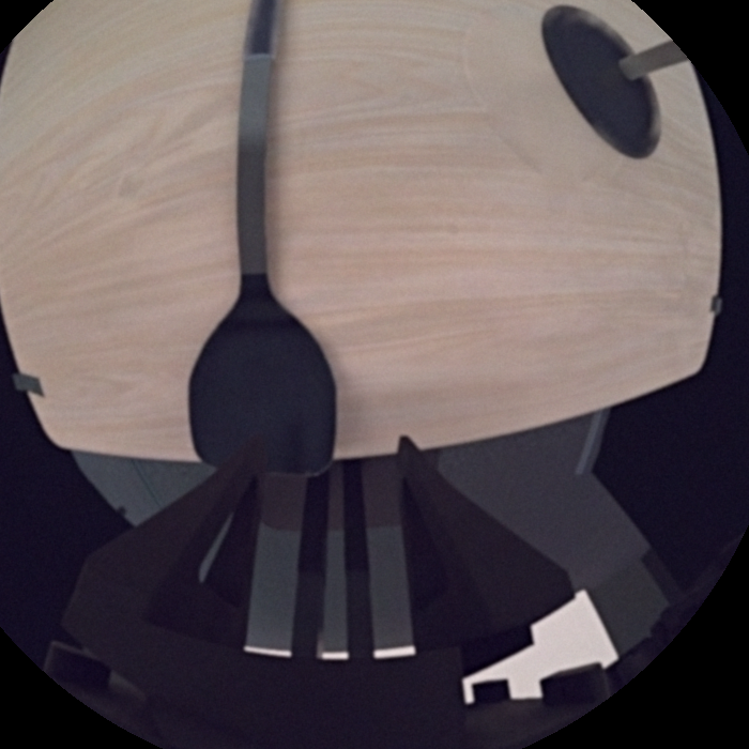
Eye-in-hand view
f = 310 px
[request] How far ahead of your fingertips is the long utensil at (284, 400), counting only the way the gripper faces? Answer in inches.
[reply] 2.4 in
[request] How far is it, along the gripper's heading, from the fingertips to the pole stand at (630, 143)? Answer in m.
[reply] 0.107 m
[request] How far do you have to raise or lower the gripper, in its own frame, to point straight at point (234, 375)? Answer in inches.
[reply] 0.7 in down
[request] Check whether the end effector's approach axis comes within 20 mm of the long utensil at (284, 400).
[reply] no
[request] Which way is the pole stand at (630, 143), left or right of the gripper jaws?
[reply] right
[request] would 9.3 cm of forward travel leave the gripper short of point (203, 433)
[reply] no
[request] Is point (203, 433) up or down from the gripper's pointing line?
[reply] down
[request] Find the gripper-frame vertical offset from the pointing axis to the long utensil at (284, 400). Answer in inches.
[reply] 1.2 in down
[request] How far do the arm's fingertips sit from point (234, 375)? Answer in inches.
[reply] 3.7 in
